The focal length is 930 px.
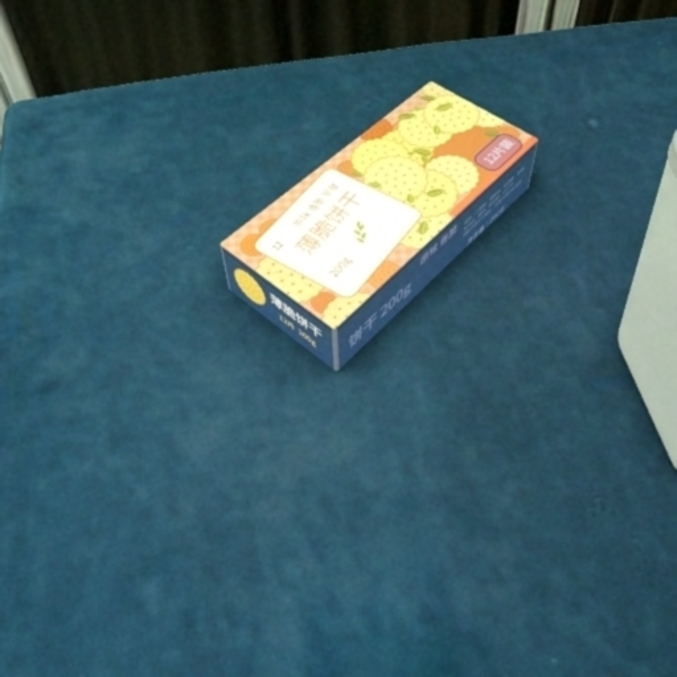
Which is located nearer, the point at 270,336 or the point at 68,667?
the point at 68,667

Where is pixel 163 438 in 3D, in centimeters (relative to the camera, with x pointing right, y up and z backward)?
(-10.4, -5.9, -55.1)

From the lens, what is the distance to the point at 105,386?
57.3cm

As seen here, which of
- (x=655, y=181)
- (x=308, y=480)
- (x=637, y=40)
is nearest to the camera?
(x=308, y=480)

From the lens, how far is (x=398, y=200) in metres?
0.59

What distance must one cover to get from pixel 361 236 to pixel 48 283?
21.5 cm

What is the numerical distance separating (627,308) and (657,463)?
92 mm

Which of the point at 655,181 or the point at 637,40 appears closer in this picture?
the point at 655,181

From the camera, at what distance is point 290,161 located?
680 millimetres

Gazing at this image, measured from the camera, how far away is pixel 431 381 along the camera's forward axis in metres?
0.57

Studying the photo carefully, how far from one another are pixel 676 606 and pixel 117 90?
545 millimetres

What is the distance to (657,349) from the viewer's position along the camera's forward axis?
1.684 ft

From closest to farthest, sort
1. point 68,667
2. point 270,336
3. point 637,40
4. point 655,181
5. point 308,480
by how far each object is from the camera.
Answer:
point 68,667 < point 308,480 < point 270,336 < point 655,181 < point 637,40

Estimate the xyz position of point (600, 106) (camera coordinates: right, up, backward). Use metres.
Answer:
(0.200, 0.177, -0.706)

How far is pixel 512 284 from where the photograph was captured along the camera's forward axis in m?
0.61

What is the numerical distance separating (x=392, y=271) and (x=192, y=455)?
0.530 feet

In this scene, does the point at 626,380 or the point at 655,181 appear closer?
the point at 626,380

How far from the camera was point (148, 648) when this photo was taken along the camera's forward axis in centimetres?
48.0

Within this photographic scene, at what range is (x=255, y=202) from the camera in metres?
0.66

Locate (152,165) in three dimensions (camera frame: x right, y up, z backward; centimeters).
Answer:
(-13.7, 12.7, -68.1)

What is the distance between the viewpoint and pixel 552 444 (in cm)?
54.2

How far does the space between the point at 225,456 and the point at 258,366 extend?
65mm

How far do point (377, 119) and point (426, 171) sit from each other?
11.6cm
